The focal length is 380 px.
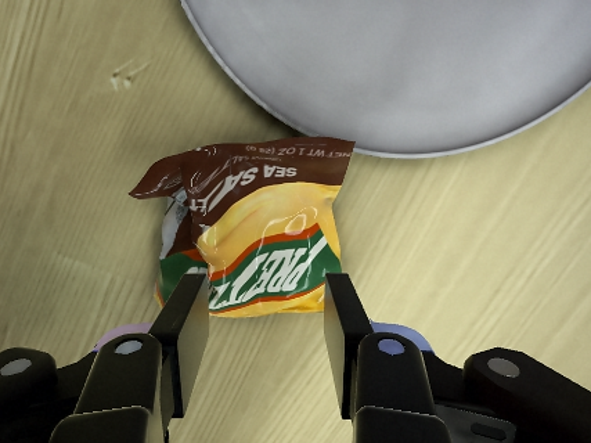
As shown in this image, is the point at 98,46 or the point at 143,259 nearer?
the point at 98,46

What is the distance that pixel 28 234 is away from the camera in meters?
0.228

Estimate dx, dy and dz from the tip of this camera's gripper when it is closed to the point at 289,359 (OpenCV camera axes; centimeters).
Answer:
(0.6, 6.8, 13.8)

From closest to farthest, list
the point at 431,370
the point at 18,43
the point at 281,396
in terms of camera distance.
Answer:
the point at 431,370 < the point at 18,43 < the point at 281,396

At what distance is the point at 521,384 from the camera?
0.213 feet

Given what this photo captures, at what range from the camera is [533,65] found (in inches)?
8.48

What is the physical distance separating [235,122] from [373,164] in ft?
0.275

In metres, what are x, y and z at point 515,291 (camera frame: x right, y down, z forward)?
(0.141, 0.045, 0.254)

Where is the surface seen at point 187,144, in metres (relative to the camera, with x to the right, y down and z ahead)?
(-0.063, -0.045, 0.220)

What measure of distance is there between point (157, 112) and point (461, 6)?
17.4cm

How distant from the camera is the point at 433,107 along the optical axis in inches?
8.61

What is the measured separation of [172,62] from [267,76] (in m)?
0.054

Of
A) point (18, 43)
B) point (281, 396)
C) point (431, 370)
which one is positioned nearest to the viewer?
point (431, 370)

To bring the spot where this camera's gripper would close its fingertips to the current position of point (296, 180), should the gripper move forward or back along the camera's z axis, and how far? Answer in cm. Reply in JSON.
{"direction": "forward", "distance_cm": 8.2}

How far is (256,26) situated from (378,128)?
8.6 cm

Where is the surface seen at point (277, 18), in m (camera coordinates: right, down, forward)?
(-0.010, -0.108, 0.203)

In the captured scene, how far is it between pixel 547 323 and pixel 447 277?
76mm

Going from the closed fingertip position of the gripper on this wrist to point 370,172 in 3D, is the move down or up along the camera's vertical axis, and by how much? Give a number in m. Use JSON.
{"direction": "up", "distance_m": 0.055}

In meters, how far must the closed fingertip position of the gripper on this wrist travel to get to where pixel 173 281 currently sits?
0.113

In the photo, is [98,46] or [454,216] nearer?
[98,46]

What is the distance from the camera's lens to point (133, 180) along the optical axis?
0.223m

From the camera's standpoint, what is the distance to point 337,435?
27.6 cm

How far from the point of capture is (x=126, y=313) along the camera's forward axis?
0.245 metres

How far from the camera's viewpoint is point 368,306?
0.252 metres

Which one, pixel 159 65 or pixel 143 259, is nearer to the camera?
pixel 159 65

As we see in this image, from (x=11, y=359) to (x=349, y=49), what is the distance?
7.93 inches

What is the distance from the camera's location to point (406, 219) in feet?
0.781
